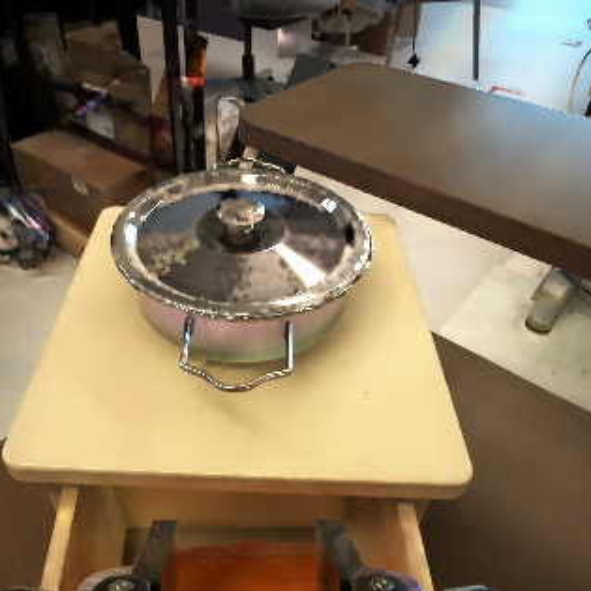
Tell me how the hand must move, in its own frame, to be at the silver pot seen at (x=214, y=331). Answer in centimeters. Answer: left: 1.1 / up: 6.2 / forward: 2.7
Left of the end effector or right of it, where's the point at (x=143, y=342)? Answer: left
Which one's closer to the fingers, the round silver cookware or the point at (x=439, y=443)? Answer: point at (x=439, y=443)
Vertical offset of the point at (x=143, y=342) w.r.t. gripper axis, end-effector frame. Answer in centimeters. Answer: up: 5.7
Along the gripper's forward direction, how far do the fingertips have left to the point at (x=143, y=342)? Answer in centimeters. Answer: 4.9
